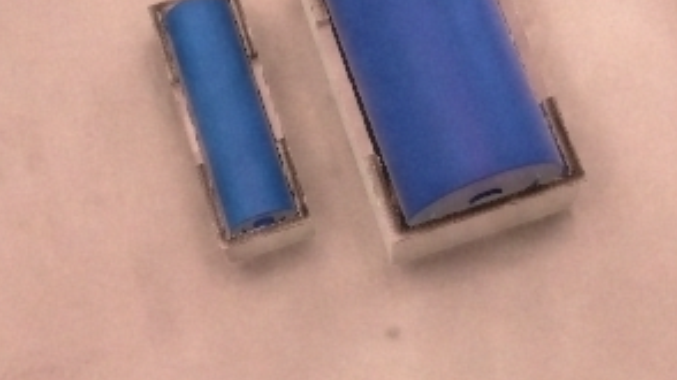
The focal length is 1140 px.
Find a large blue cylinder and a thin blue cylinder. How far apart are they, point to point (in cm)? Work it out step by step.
Large blue cylinder: pixel (404, 24), depth ≈ 21.5 cm
Thin blue cylinder: pixel (229, 104), depth ≈ 23.0 cm
Difference across the image ≈ 3.8 cm
Depth difference = 23.0 - 21.5 = 1.5 cm
Straight-line distance = √(difference across the image² + depth difference²) = √(3.8² + 1.5²) = 4.1 cm
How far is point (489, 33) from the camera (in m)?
0.217
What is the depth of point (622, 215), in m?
0.239
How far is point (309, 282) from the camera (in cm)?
23.5
